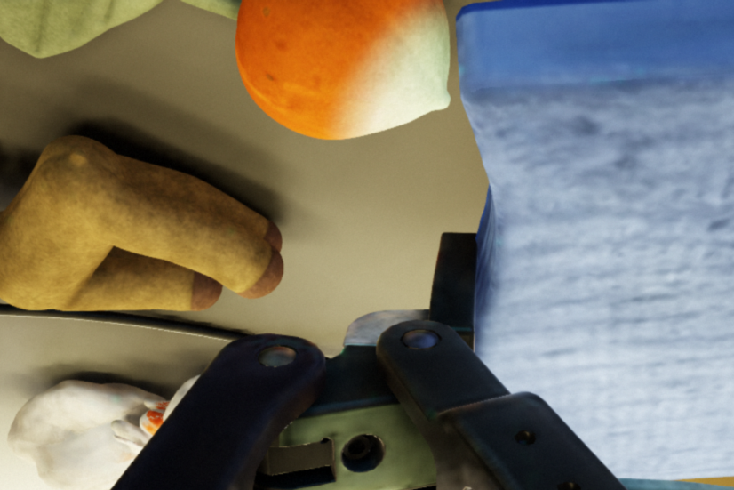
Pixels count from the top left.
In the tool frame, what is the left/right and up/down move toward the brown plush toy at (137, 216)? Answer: Left 18.8 centimetres, then down 8.6 centimetres.
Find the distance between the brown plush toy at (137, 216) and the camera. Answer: 42.2 centimetres.
